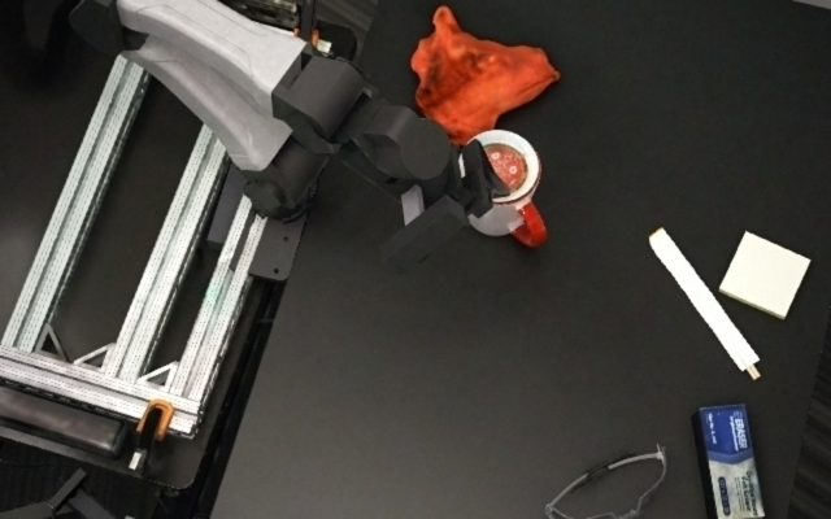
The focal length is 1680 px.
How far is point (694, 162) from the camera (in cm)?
195.0
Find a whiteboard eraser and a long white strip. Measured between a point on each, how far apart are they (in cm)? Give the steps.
Whiteboard eraser: pixel (730, 431), depth ≈ 180.3 cm
Long white strip: pixel (717, 315), depth ≈ 187.5 cm
Offset across the image ≈ 12.2 cm
Depth offset = 187.5 − 180.3 = 7.2 cm
Straight-line distance = √(offset across the image² + depth offset²) = √(12.2² + 7.2²) = 14.2 cm
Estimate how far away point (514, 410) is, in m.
1.843
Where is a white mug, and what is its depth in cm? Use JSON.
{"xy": [512, 210], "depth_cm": 183.9}
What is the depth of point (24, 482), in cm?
268.3
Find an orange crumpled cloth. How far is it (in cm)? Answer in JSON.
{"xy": [466, 109], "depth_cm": 195.5}
